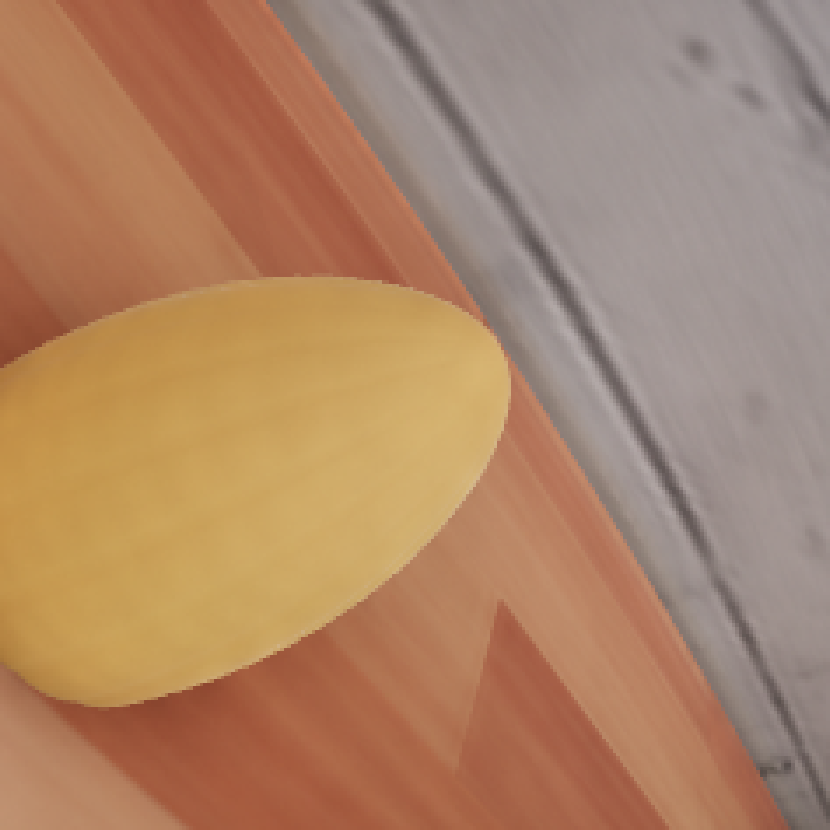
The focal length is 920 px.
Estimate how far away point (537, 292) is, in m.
0.161
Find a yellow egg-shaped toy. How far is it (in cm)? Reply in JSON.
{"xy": [229, 415], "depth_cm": 5.5}
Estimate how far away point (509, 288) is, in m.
0.162
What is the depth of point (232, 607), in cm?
6.0
